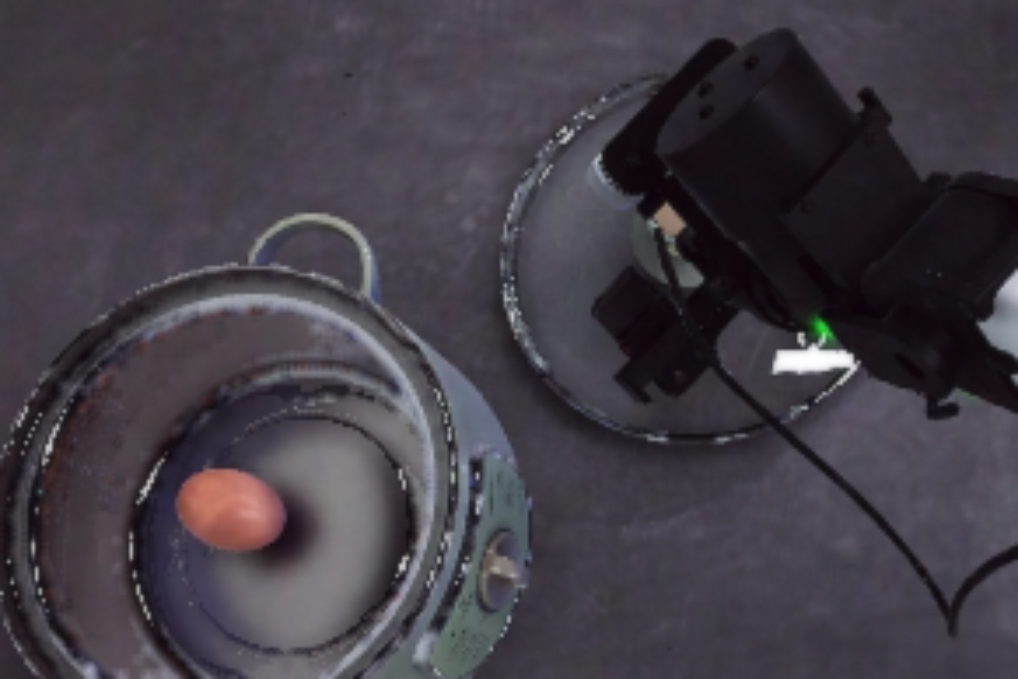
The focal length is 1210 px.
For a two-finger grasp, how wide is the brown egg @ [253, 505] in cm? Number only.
5.3
